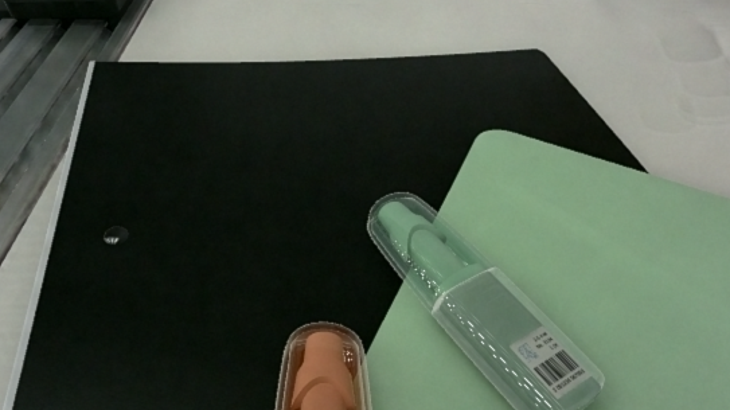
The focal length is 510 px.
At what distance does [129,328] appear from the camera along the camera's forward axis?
0.148 m

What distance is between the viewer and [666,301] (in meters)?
0.178

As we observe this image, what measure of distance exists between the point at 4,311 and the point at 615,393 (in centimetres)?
19.9

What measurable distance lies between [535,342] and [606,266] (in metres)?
0.057

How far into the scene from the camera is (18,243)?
0.187m

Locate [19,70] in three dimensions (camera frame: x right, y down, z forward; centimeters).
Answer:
(-19.3, -7.5, 26.9)

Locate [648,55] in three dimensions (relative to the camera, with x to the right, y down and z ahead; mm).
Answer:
(154, -82, 304)

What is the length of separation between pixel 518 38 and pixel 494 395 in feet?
0.751

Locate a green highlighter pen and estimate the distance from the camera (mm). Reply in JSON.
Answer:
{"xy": [516, 348], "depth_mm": 142}

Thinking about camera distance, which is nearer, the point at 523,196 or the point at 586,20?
the point at 523,196

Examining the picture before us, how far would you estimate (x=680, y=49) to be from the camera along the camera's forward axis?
0.310 meters

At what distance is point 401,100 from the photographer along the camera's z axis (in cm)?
25.3

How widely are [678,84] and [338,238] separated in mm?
211

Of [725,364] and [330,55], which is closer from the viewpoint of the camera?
[725,364]

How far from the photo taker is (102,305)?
0.152 metres

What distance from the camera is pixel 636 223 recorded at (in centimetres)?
20.3

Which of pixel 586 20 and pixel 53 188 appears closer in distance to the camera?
pixel 53 188

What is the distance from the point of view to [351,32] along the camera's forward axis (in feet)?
1.015
